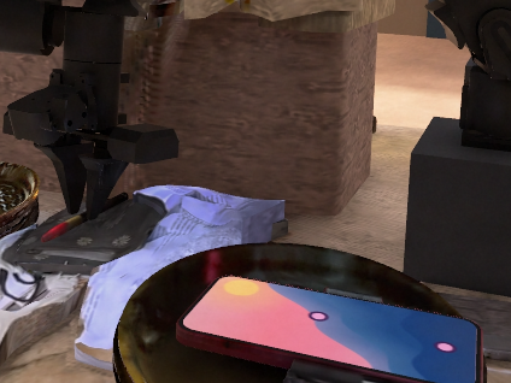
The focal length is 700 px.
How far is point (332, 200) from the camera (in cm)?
80.5
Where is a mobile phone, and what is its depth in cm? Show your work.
Position in the image: (304, 329)
Edges: (193, 303), (483, 367)
Size in the image = sqrt((483 - 193)**2 + (367 - 303)**2) = 297 px
True size ~ 15.3 cm
Depth = focal length * true size / size in the image = 700 * 15.3 / 297 = 36.1 cm
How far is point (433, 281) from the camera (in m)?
0.64
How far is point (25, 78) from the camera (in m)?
0.88
